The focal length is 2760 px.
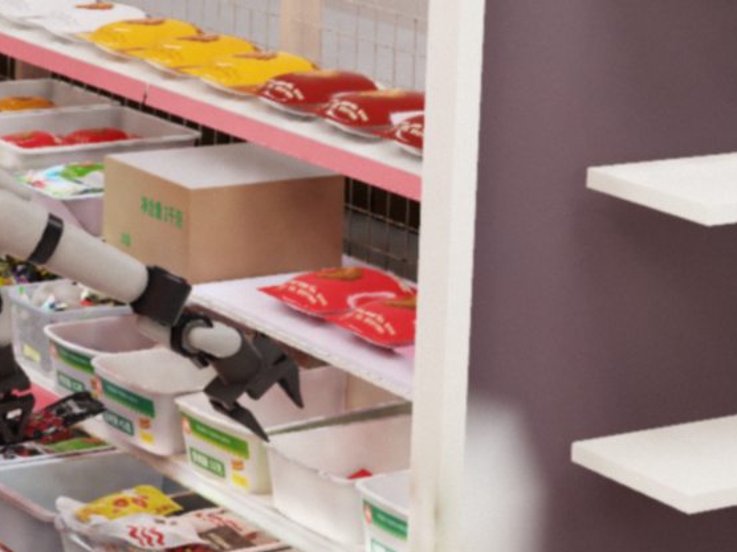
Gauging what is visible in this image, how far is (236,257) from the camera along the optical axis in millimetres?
3884

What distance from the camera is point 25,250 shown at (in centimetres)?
326.5

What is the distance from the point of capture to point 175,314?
10.937ft

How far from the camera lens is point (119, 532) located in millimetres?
3897

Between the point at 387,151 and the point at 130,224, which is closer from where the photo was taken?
the point at 387,151

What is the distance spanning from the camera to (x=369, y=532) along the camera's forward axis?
11.340ft

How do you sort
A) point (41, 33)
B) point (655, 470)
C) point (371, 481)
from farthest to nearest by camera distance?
point (41, 33)
point (371, 481)
point (655, 470)

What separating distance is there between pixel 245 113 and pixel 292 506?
1.897ft

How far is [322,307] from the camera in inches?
143.84

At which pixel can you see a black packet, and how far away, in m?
(66, 412), 3.891 m

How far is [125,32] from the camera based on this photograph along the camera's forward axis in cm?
419.5

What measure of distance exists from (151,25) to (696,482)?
54.59 inches

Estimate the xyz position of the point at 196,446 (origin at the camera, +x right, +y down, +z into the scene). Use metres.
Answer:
(-0.235, 0.234, 3.772)

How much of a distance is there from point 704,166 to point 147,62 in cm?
118.0

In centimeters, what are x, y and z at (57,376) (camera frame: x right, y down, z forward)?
(-46.7, 15.1, 414.1)

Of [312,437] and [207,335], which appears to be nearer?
[207,335]

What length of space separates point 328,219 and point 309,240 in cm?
4.1

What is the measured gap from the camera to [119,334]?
13.882 feet
